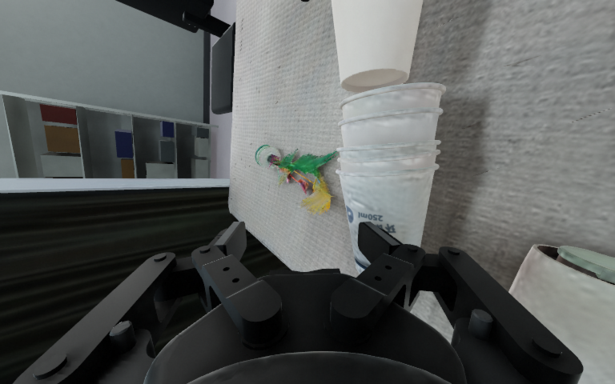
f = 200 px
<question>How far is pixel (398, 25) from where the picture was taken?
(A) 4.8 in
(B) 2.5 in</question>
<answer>(A)</answer>
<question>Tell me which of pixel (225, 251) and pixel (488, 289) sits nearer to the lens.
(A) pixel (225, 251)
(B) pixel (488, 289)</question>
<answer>(B)</answer>
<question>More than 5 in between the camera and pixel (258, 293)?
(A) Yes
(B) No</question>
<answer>(B)</answer>
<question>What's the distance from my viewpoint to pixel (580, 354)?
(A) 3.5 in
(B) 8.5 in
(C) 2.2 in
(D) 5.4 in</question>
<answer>(A)</answer>
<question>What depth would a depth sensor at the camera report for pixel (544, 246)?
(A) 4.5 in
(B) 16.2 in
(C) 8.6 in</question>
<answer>(A)</answer>
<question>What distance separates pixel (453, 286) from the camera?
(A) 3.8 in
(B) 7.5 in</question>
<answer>(A)</answer>
